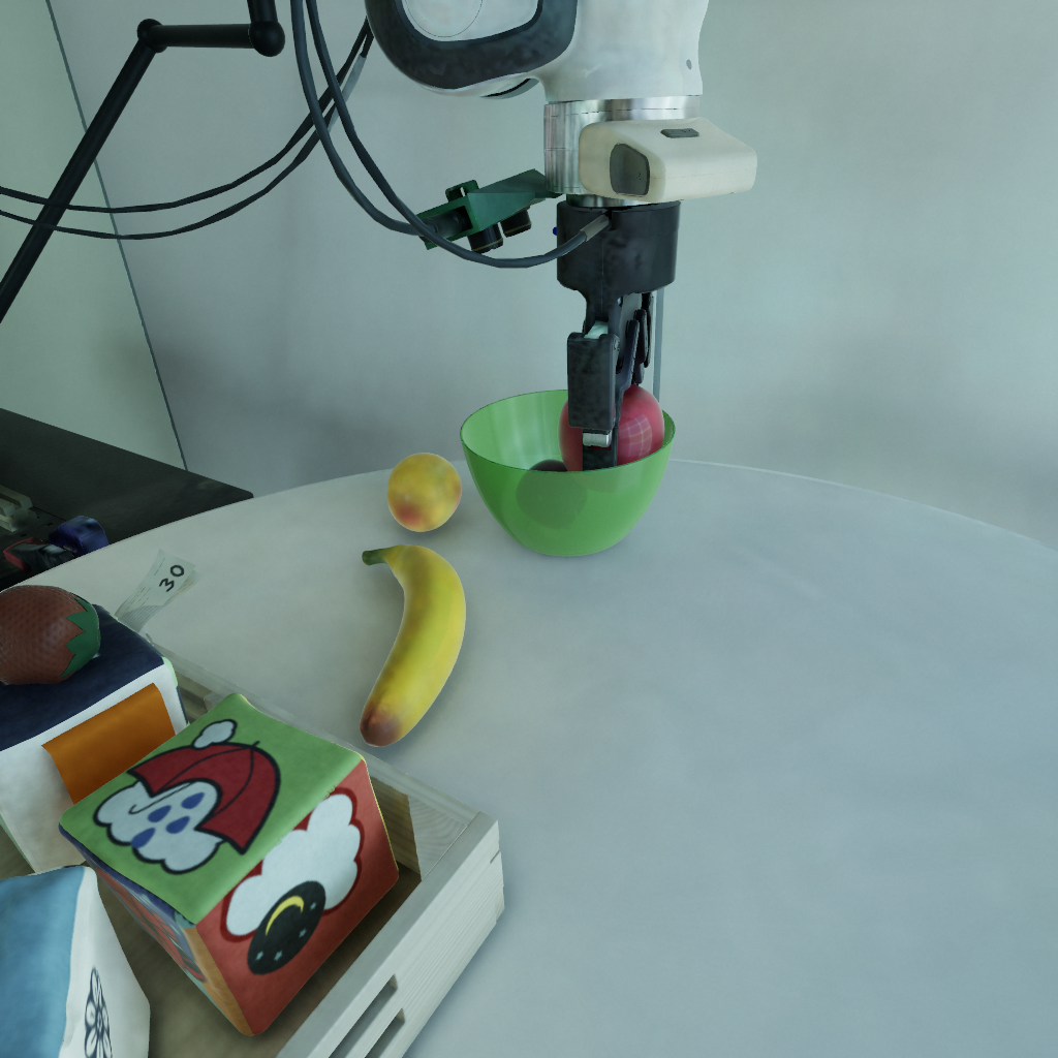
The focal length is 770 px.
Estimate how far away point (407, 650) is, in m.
0.412
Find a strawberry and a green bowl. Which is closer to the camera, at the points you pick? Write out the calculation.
Strawberry: at (67, 638), depth ≈ 31.6 cm
Green bowl: at (521, 423), depth ≈ 61.2 cm
Comparison: 31.6 < 61.2
Answer: strawberry
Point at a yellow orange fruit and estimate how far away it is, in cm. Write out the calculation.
Location: (421, 489)
Edges: (394, 519), (450, 464)
Size in the image = √((450 - 394)² + (519 - 464)²) = 78 px
Physical size ≈ 5.9 cm
Depth = focal length · physical size / size in the image = 770 · 5.9 / 78 = 58.2 cm
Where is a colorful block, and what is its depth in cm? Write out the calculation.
Location: (253, 868)
Edges: (149, 934), (346, 748)
Size in the image = √((346 - 149)² + (934 - 748)²) = 271 px
Physical size ≈ 9.4 cm
Depth = focal length · physical size / size in the image = 770 · 9.4 / 271 = 26.7 cm
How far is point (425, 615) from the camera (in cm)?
43.4
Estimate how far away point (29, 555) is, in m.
0.656
